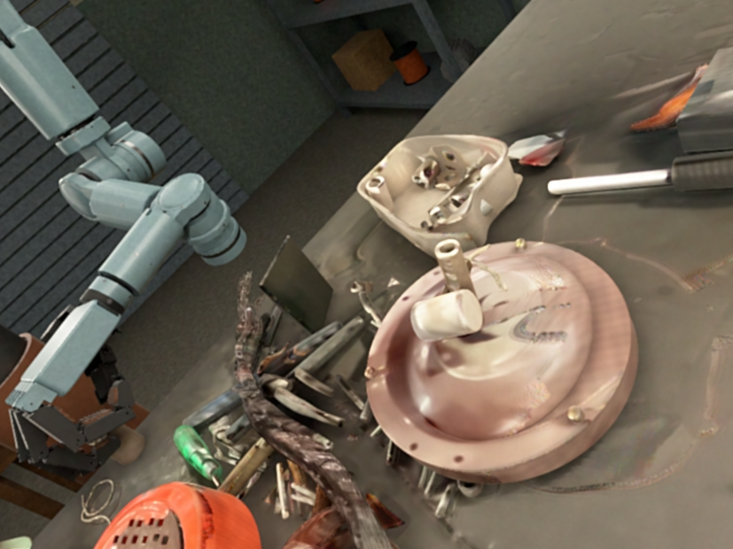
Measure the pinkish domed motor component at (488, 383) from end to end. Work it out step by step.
Real size ~ 19.6 cm
Opposite edges: (427, 468), (582, 255)
Size in the image = sqrt((582 - 427)**2 + (468 - 255)**2) = 263 px
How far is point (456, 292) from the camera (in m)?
0.343
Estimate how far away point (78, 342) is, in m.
0.505
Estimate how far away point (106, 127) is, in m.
0.781
